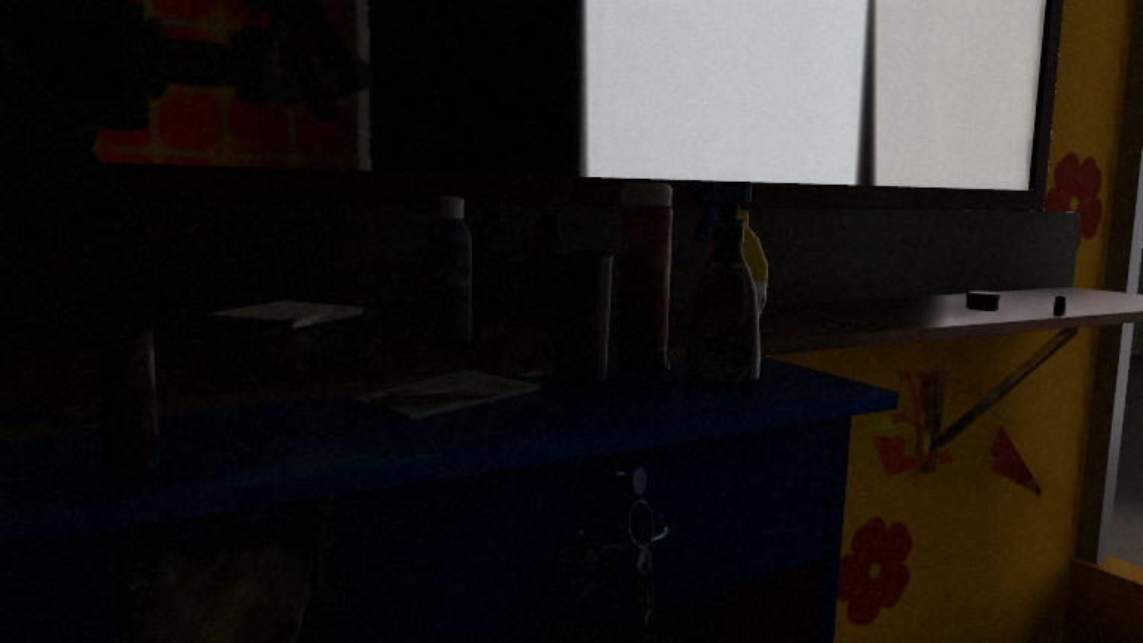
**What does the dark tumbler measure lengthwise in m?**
0.134

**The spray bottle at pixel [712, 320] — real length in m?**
0.137

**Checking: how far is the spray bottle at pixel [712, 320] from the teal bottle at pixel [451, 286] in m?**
0.331

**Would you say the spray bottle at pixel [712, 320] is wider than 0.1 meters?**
No

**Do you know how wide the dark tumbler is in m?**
0.052

